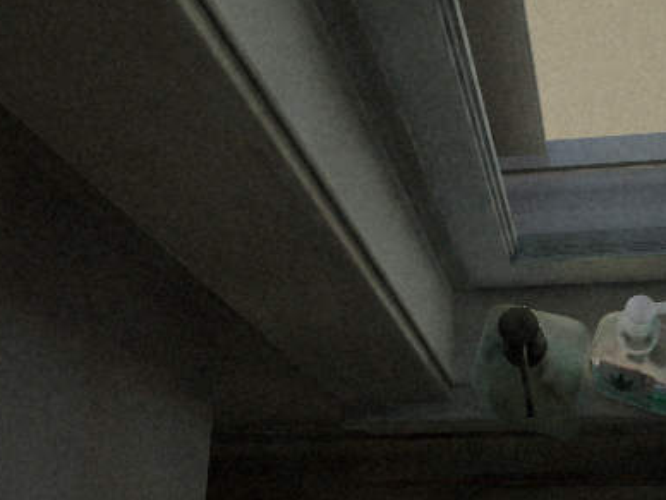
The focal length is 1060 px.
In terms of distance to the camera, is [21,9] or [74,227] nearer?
[21,9]

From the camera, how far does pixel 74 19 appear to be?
327 mm

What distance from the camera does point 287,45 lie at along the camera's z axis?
0.421m

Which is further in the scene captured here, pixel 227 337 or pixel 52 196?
pixel 227 337

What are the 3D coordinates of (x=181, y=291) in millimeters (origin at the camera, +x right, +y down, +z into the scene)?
(-89, 24, 623)

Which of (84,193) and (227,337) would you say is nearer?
(84,193)

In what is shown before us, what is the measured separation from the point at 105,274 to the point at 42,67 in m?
0.188

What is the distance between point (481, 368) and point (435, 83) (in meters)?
0.238

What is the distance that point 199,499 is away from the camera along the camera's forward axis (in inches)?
25.15

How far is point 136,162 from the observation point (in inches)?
16.77

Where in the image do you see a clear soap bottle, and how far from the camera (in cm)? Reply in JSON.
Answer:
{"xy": [639, 382], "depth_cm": 73.4}

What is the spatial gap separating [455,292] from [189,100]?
1.710 feet

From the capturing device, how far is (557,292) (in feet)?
2.773

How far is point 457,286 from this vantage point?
848 mm

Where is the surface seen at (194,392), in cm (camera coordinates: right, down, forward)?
(-8.2, 8.4, 63.8)

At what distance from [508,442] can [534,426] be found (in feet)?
0.804

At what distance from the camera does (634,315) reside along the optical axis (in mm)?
650

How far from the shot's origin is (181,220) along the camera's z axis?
48.5 cm
